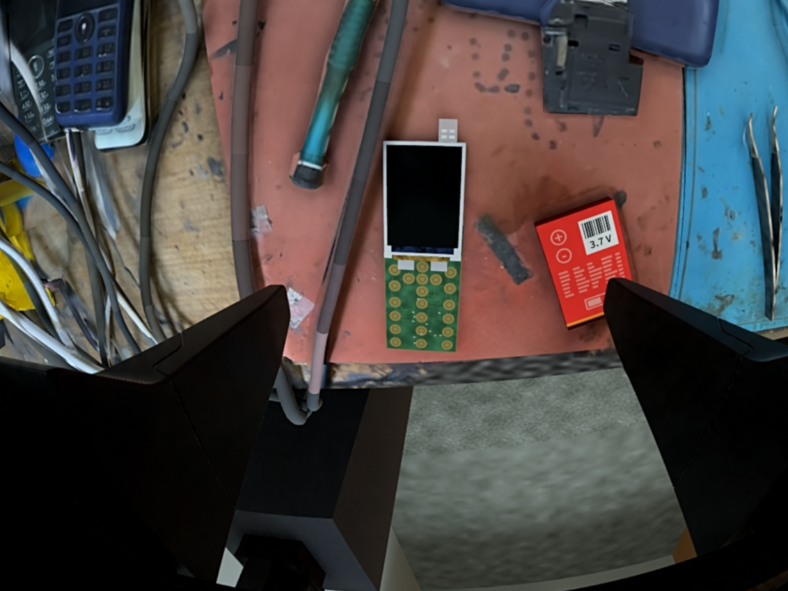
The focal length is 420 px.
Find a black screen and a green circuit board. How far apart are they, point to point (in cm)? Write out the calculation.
Black screen: pixel (433, 216), depth ≈ 16.8 cm
Green circuit board: pixel (428, 305), depth ≈ 18.6 cm
Gap in the image plane ≈ 3.8 cm
Depth gap = 18.6 − 16.8 = 1.8 cm
Total distance = √(gap in the image plane² + depth gap²) = √(3.8² + 1.8²) = 4.2 cm
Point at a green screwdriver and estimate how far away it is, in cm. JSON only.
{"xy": [365, 3], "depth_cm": 13.3}
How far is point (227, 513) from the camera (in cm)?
7.0
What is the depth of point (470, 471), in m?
1.323
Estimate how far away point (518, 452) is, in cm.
127.2
